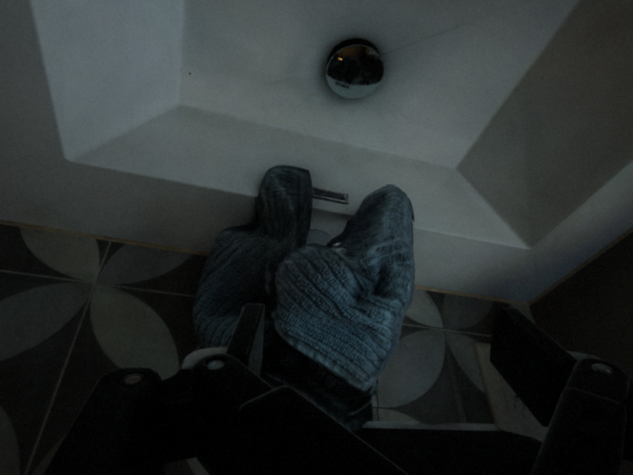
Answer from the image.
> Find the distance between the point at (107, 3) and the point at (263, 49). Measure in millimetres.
161 millimetres.
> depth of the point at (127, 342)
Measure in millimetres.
457 millimetres.
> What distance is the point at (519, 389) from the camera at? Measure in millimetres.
136 millimetres.
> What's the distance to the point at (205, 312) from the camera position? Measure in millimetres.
403 millimetres.
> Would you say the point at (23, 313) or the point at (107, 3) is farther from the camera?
The point at (23, 313).
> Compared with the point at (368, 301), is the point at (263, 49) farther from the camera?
Yes.
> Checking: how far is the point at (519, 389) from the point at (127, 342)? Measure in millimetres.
424 millimetres.
